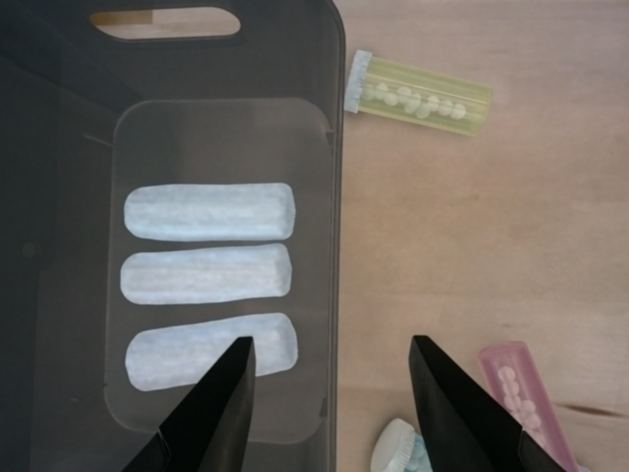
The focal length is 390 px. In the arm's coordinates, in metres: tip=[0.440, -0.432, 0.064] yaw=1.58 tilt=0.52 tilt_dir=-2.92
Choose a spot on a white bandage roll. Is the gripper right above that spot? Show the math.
White bandage roll: at (203, 218)
Where the gripper would land: (334, 345)
Offset right in the picture: about -0.063 m
Offset up in the picture: about 0.042 m
Picture right, in the arm's axes = (cos(yaw), sin(yaw)) = (cos(1.58), sin(1.58)) = (-0.009, 1.000)
Picture up, in the arm's axes = (-sin(yaw), cos(yaw)) = (-1.000, -0.009)
Move = offset right * picture right + offset up * picture up = -0.063 * (-0.009, 1.000) + 0.042 * (-1.000, -0.009) = (-0.041, -0.063) m
Target = tip + move = (0.440, -0.432) + (-0.041, -0.063) = (0.399, -0.495) m
Distance to move = sqrt((-0.041)^2 + (-0.063)^2) = 0.075 m
Lined up (within 0.02 m)? 0.075 >= 0.02, so no
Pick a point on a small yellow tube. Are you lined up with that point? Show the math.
Small yellow tube: at (415, 93)
Where the gripper would land: (334, 345)
Offset right in the picture: about 0.032 m
Offset up in the picture: about 0.097 m
Picture right, in the arm's axes = (cos(yaw), sin(yaw)) = (cos(1.58), sin(1.58)) = (-0.009, 1.000)
Picture up, in the arm's axes = (-sin(yaw), cos(yaw)) = (-1.000, -0.009)
Move = offset right * picture right + offset up * picture up = 0.032 * (-0.009, 1.000) + 0.097 * (-1.000, -0.009) = (-0.097, 0.031) m
Target = tip + move = (0.440, -0.432) + (-0.097, 0.031) = (0.343, -0.401) m
Distance to move = sqrt((-0.097)^2 + 0.031^2) = 0.102 m
Lined up (within 0.02 m)? 0.102 >= 0.02, so no
